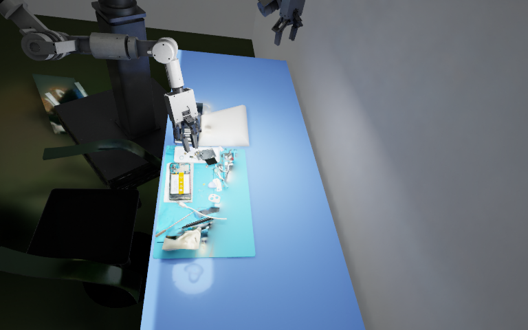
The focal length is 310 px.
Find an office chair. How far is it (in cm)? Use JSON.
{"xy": [72, 251], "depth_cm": 113.5}
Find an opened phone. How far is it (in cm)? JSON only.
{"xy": [181, 172], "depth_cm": 108.4}
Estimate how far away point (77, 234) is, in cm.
117.8
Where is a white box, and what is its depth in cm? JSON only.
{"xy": [218, 123], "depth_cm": 124.5}
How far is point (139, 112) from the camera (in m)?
1.499
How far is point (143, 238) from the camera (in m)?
1.675
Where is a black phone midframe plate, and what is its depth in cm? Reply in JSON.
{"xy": [207, 153], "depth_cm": 116.5}
